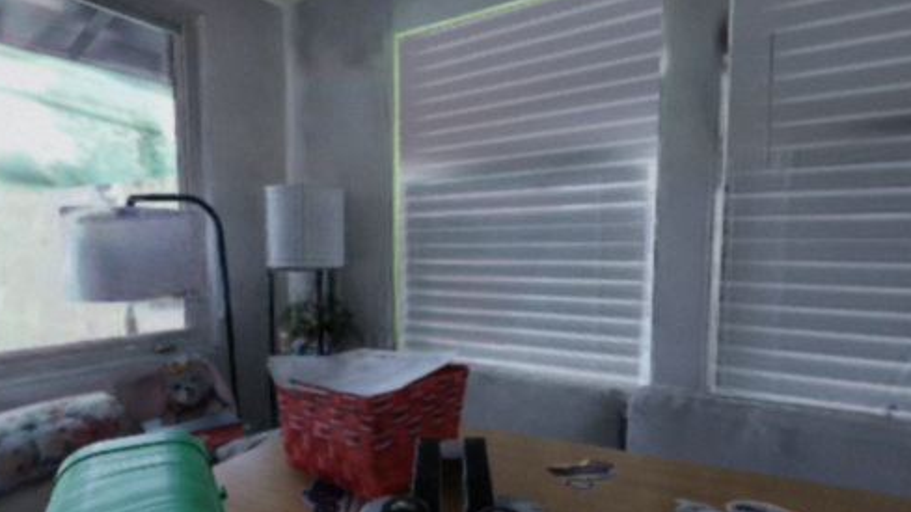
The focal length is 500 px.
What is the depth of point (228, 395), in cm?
182.5
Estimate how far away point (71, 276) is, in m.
1.295
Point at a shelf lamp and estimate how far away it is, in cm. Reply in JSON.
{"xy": [306, 224], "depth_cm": 185.9}
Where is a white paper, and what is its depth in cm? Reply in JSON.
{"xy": [377, 375], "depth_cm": 45.4}
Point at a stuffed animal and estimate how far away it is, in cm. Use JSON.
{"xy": [185, 388], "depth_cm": 157.2}
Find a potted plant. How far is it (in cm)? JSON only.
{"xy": [308, 341], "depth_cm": 198.5}
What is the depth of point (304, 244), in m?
1.857
